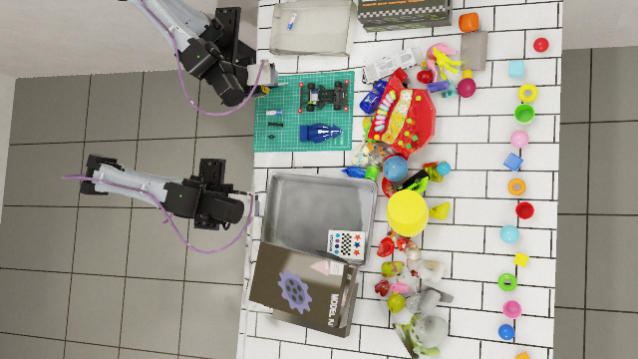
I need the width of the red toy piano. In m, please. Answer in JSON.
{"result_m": 0.16}
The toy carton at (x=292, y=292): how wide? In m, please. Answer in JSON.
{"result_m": 0.15}
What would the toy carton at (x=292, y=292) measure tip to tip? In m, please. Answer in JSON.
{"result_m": 0.23}
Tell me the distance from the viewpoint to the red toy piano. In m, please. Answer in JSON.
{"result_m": 1.40}
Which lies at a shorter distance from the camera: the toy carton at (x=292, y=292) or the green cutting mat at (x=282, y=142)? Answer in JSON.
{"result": "toy carton"}
